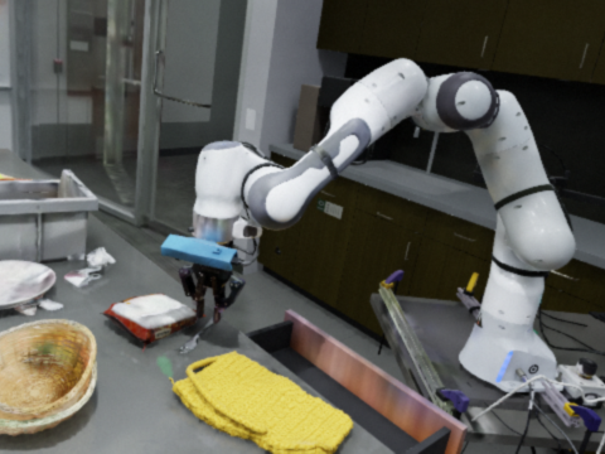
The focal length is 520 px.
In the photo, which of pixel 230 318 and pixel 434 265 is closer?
pixel 434 265

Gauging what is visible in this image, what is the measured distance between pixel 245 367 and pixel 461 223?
174.7 cm

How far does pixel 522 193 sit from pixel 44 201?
3.389 ft

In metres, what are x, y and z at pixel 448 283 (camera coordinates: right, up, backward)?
(0.701, -0.271, -2.530)

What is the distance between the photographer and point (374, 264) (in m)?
2.842

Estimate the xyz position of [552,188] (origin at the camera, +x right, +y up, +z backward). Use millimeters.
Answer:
(487, 75, -1033)

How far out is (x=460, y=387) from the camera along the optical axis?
1.134m

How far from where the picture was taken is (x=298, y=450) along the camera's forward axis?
757mm

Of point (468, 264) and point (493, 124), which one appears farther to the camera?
point (468, 264)

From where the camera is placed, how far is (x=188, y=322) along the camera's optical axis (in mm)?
1058

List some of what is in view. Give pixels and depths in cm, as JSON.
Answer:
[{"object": "grey bin", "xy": [40, 226], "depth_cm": 120.3}, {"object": "yellow cloth", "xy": [237, 410], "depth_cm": 82.5}]

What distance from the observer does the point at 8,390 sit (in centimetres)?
78.8

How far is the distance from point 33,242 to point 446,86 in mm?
987

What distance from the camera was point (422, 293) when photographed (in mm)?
2640

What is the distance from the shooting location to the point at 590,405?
3.825ft

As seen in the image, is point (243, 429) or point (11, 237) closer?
point (243, 429)

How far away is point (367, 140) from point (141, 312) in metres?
0.549

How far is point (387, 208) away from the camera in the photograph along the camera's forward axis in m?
2.738
